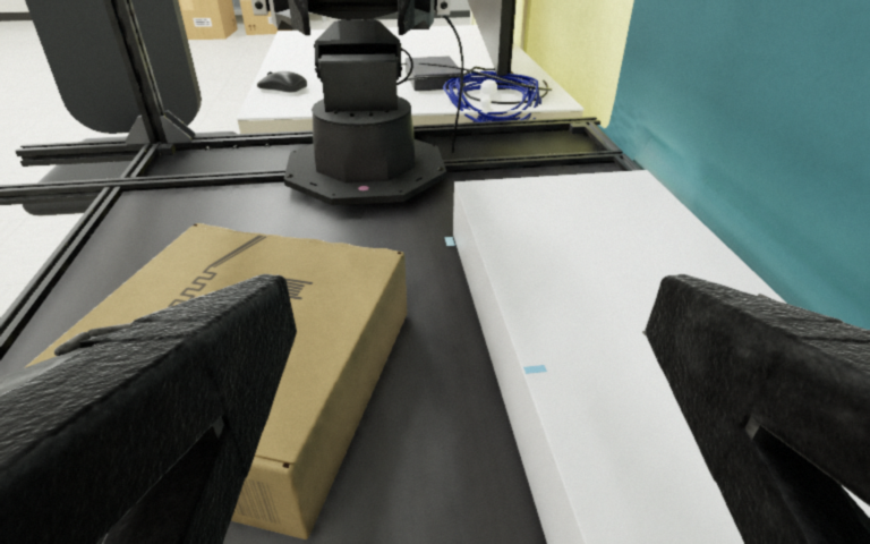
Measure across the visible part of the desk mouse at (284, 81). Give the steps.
Actual size: about 9.6 cm
Opposite edges: (263, 78), (306, 84)
Apparent size = sqrt((306 - 263)^2 + (84 - 78)^2) = 43 px
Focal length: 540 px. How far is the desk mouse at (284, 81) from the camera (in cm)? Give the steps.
Distance from the camera = focal length * actual size / apparent size = 540 * 9.6 / 43 = 120.6 cm
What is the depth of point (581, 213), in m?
0.506
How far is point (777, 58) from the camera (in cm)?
47.6
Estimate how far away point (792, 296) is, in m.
0.480
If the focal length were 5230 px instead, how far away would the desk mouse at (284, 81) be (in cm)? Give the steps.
Distance from the camera = focal length * actual size / apparent size = 5230 * 9.6 / 43 = 1167.6 cm
